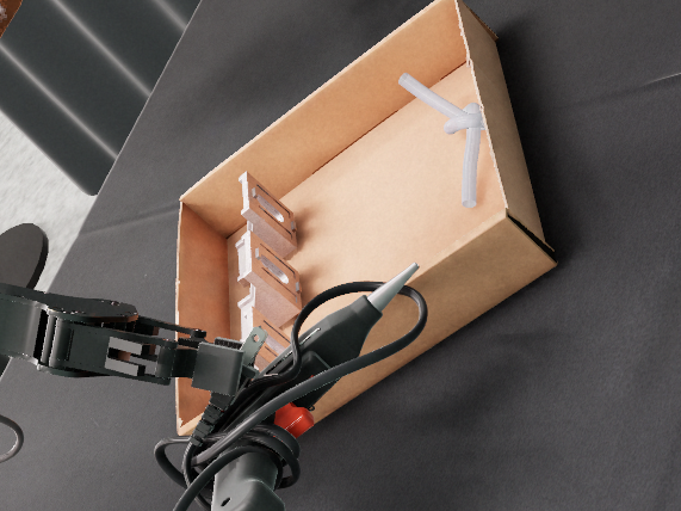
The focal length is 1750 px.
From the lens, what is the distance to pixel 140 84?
2623 mm

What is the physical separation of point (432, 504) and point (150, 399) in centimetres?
26.0

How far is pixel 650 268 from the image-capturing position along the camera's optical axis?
764 mm

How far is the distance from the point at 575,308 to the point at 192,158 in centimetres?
41.1

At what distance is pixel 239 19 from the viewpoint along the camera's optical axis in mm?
1216

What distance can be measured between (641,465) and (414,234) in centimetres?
23.3

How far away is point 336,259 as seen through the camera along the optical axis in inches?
36.68

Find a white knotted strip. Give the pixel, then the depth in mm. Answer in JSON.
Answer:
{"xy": [472, 114], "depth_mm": 893}

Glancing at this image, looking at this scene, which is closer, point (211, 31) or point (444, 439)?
point (444, 439)

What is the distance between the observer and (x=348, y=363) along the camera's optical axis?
706mm

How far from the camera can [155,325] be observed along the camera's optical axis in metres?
0.76

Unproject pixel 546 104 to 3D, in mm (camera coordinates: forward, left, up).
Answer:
(890, -102, 75)

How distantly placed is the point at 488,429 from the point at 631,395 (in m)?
0.07

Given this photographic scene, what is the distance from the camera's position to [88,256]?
1.15 metres

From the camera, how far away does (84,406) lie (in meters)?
1.03

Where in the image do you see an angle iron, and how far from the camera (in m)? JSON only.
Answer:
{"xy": [261, 207], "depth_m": 0.955}

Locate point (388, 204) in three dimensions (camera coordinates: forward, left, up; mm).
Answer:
(930, -25, 27)
